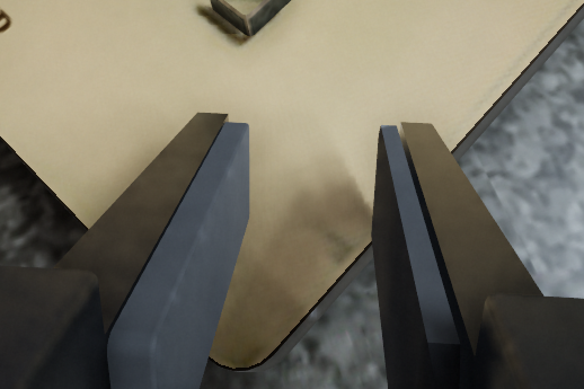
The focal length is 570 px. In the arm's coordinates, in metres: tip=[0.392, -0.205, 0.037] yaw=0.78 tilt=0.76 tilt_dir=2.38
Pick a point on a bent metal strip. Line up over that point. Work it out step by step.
Bent metal strip: at (259, 15)
Spot straight below the gripper: (314, 200)
Error right in the picture ≈ -0.011 m
Error up in the picture ≈ 0.032 m
Picture right, in the arm's axes = (cos(yaw), sin(yaw)) = (cos(0.78), sin(0.78)) = (0.711, 0.703)
Picture up, in the arm's axes = (-sin(yaw), cos(yaw)) = (-0.703, 0.711)
Move = error right × picture right + error up × picture up = -0.011 × (0.711, 0.703) + 0.032 × (-0.703, 0.711) = (-0.030, 0.015) m
Target = tip + move = (0.392, -0.205) + (-0.030, 0.015) = (0.362, -0.190) m
Length of the move = √((-0.030)² + 0.015²) = 0.034 m
Lined up before the move (within 0.02 m)? 0.034 ≥ 0.02, so no
